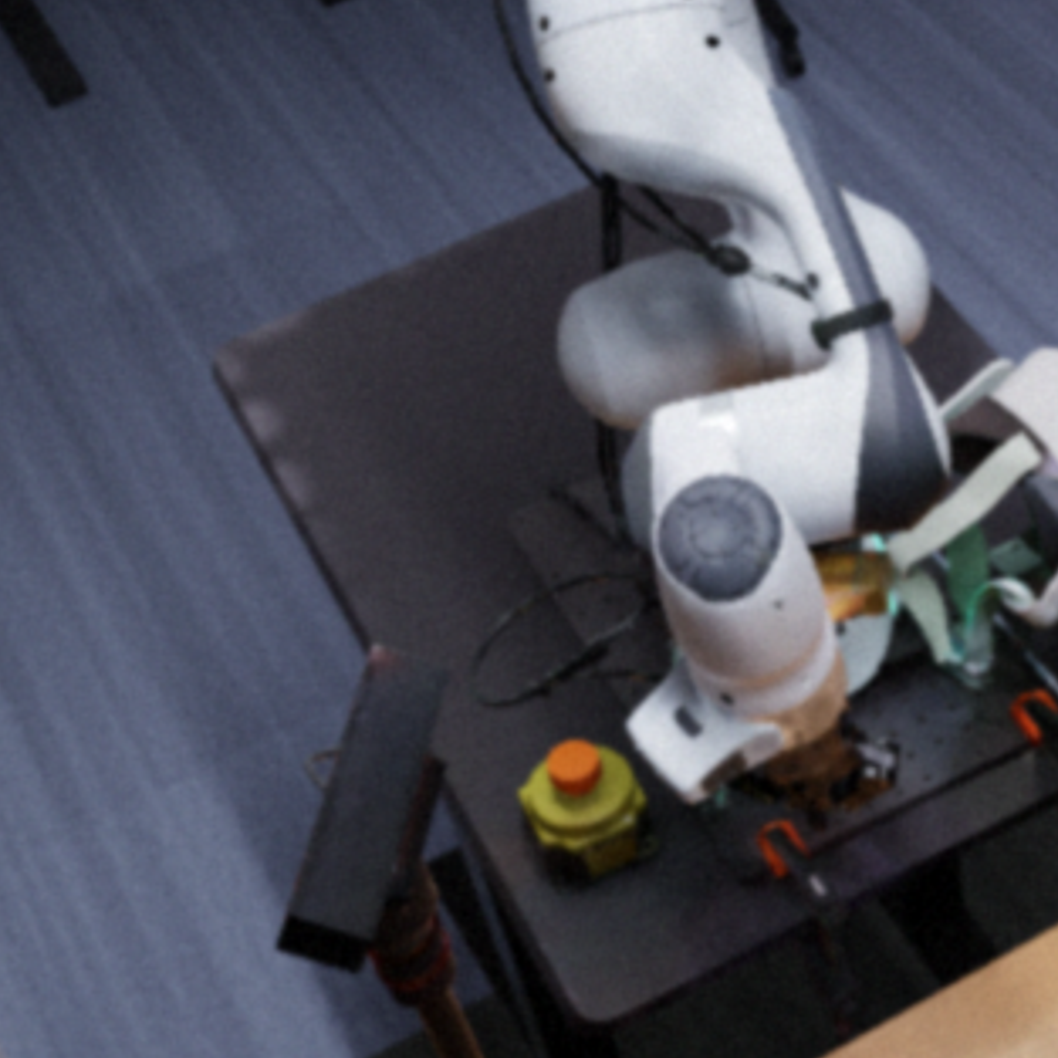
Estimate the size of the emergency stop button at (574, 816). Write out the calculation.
Real span ≈ 9.0 cm
Edge pixels: (531, 838), (638, 785)
Span in the image = √((638 - 531)² + (838 - 785)²) = 119 px
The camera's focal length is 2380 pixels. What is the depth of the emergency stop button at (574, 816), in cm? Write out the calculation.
Depth = focal length · real span / span in the image = 2380 · 9.0 / 119 = 180.0 cm
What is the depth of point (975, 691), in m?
1.849
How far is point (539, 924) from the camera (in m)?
1.765
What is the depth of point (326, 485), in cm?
211.6
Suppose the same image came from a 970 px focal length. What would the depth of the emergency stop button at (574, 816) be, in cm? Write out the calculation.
Depth = focal length · real span / span in the image = 970 · 9.0 / 119 = 73.4 cm
